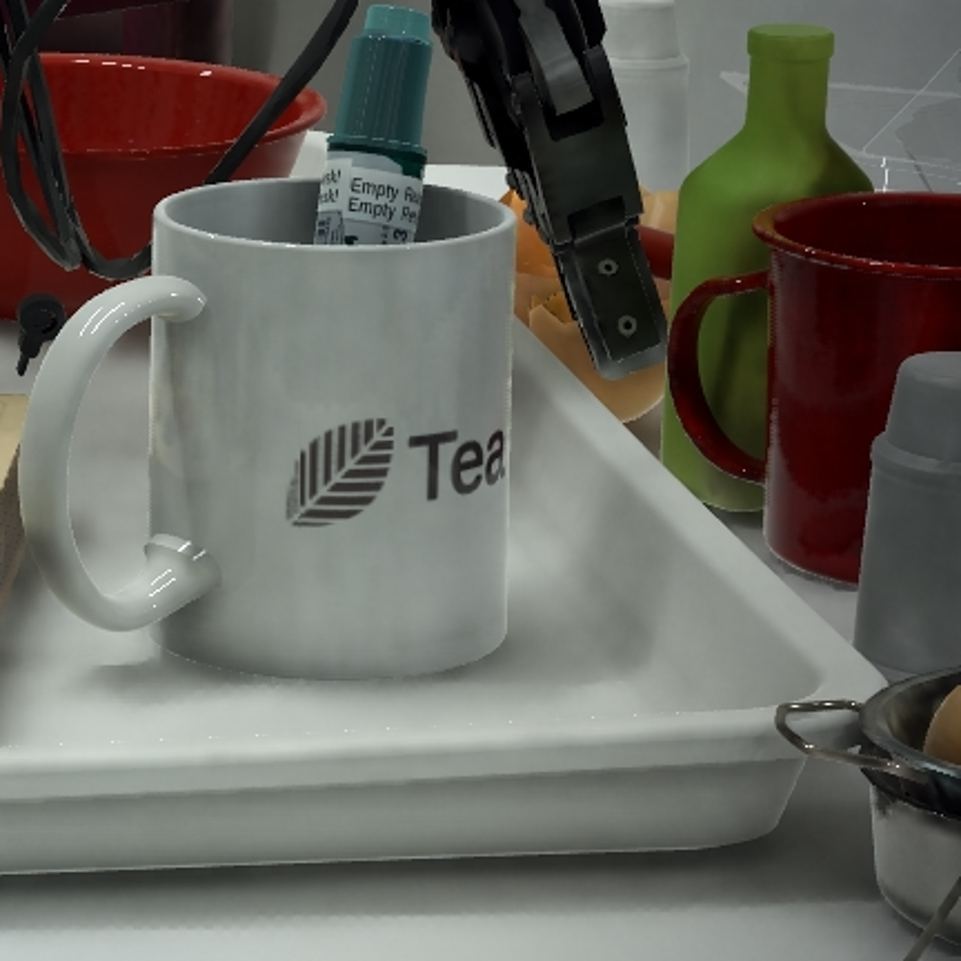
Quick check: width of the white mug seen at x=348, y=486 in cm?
approximately 10.9 cm
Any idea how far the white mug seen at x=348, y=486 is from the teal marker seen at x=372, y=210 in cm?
approximately 7.3 cm
